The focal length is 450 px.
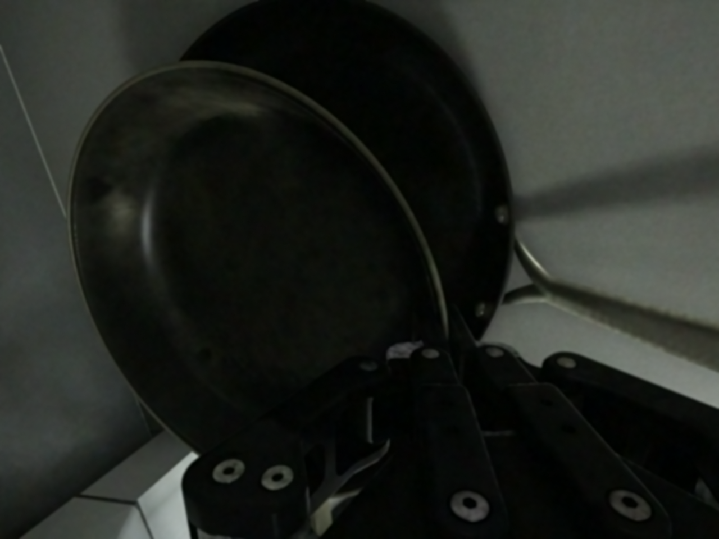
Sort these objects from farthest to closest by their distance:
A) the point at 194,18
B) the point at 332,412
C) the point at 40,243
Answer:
the point at 40,243, the point at 194,18, the point at 332,412

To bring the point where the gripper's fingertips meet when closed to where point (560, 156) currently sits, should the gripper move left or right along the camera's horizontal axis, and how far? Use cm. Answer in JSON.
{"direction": "right", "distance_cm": 8.5}

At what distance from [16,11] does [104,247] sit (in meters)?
0.32

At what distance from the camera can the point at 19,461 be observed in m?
0.39

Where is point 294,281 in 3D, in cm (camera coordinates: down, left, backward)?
(0.6, 3.2, -22.0)

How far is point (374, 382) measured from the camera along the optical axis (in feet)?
0.38

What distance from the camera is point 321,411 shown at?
0.10m

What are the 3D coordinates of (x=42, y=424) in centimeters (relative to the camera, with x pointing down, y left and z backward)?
(13.9, 28.5, -40.6)

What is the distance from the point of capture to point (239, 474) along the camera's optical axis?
0.276 ft

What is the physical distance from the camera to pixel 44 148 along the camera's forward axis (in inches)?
17.07

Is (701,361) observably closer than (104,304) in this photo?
Yes

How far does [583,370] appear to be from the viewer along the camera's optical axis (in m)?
0.12

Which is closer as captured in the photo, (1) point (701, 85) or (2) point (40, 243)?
(1) point (701, 85)

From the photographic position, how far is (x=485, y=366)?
0.12 m

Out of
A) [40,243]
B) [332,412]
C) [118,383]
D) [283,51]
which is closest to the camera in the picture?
[332,412]

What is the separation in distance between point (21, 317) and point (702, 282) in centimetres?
51.4

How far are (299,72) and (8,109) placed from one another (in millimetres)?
308

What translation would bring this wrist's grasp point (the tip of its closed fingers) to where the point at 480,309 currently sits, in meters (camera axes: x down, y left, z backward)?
(0.001, -0.044, -0.095)

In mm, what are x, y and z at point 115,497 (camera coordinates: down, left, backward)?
(198, 213, -393)

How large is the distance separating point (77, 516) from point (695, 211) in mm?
496

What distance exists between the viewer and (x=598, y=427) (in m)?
0.12

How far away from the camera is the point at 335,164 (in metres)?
0.19

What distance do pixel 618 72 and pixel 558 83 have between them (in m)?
0.03

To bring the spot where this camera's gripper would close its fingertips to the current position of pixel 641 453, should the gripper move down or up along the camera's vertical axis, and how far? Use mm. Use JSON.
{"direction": "down", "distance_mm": 22}

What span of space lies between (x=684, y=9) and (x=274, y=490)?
0.27 metres

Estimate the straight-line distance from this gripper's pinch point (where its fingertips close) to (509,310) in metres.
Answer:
0.14
